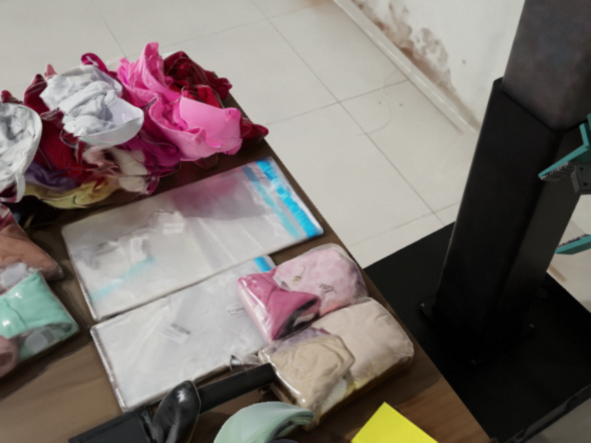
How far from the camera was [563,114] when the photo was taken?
0.98 meters

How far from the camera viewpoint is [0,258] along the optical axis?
43.46 inches

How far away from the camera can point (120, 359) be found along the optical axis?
1.03 m

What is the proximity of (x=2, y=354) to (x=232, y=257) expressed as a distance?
37.0cm

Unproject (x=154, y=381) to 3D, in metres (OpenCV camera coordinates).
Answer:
(-0.198, 0.225, 1.010)

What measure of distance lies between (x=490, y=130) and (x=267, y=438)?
58.0 cm

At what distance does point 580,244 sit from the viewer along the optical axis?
2.468ft

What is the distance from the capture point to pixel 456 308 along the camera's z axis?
1.41 metres

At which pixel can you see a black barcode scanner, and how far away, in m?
(177,414), 0.918 m

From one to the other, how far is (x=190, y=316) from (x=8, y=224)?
329 mm

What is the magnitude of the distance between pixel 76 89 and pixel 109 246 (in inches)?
11.12

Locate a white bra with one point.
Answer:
[105,126]

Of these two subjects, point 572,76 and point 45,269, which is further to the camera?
point 45,269

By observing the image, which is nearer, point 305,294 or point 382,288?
point 305,294

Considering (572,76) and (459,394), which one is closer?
(572,76)

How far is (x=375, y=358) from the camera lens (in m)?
0.98

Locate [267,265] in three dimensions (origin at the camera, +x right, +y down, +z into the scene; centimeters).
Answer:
(-4.5, 7.1, 115.2)

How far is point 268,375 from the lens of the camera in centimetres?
98.3

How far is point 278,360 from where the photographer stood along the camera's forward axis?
99.8cm

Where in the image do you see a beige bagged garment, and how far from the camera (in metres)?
(304, 378), 0.973 metres
